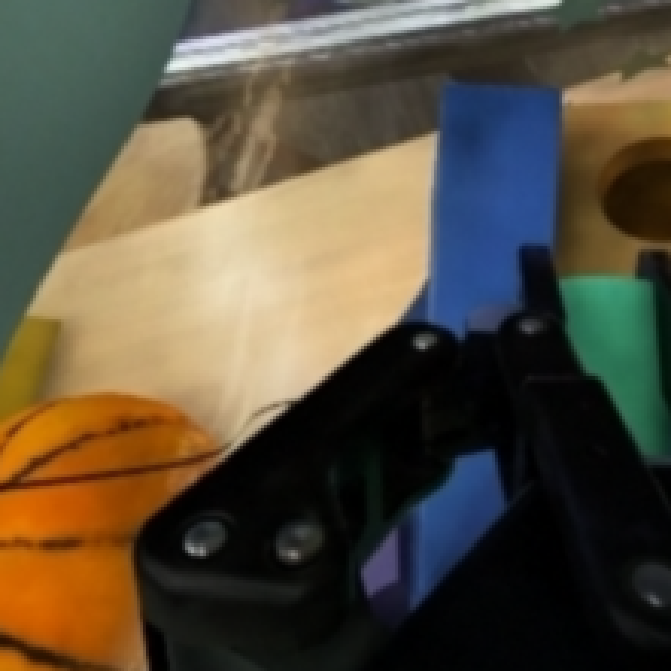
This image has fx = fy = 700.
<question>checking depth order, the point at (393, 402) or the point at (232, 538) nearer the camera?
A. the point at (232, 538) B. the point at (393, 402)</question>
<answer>A.</answer>
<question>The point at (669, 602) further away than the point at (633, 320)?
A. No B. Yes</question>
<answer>A.</answer>
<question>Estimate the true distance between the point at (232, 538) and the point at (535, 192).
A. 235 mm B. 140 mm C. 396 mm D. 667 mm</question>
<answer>B.</answer>
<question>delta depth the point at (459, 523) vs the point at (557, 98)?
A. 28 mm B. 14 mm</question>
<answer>A.</answer>
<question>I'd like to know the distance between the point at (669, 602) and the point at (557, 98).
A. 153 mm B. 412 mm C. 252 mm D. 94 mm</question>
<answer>A.</answer>
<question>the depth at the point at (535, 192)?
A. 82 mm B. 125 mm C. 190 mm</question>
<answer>C.</answer>
